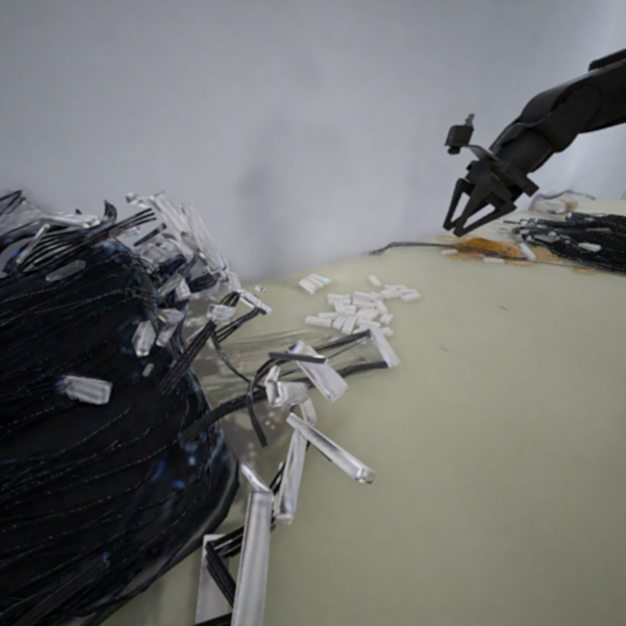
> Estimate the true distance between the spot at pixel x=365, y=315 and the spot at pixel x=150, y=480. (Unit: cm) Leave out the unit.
20.3
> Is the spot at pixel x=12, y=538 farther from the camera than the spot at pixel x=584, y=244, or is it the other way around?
spot at pixel x=584, y=244
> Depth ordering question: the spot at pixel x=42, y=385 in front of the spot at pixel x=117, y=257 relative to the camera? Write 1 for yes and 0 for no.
1
